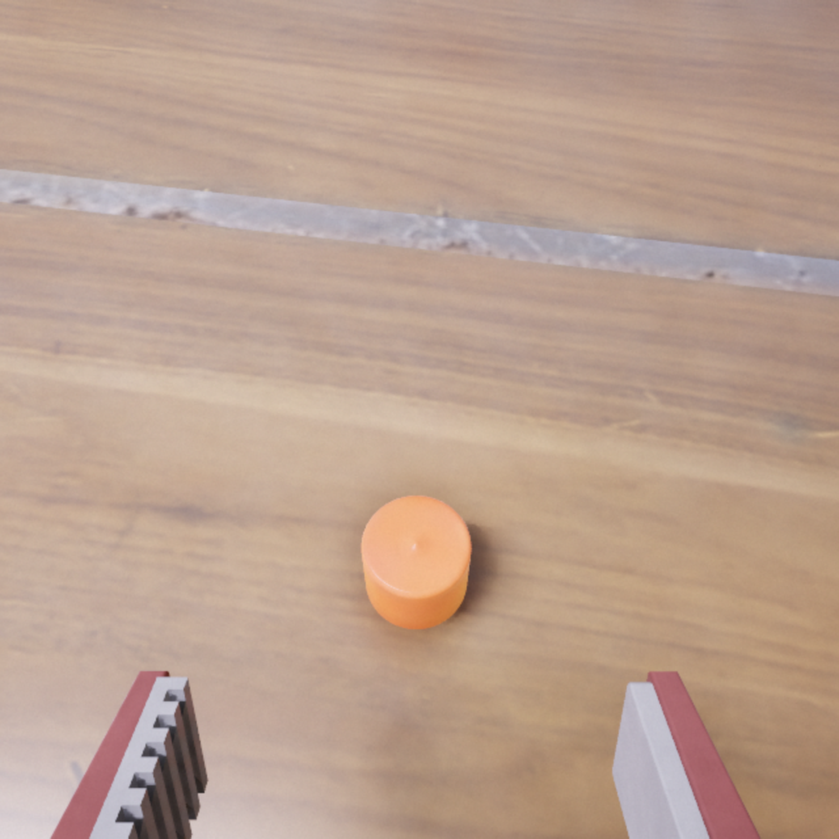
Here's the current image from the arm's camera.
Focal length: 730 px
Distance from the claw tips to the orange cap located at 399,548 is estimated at 76 millimeters.
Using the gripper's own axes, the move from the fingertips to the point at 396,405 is 6 millimeters left, 15 millimeters down and 133 millimeters forward.
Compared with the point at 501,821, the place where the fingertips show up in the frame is higher.
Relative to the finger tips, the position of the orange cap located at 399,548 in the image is higher.
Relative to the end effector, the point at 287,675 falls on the left.
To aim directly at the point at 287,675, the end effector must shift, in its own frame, down.
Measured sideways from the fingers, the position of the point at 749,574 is 91 millimeters right.
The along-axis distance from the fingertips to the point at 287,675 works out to 64 millimeters.
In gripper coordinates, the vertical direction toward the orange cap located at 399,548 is down.
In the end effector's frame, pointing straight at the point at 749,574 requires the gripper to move down.
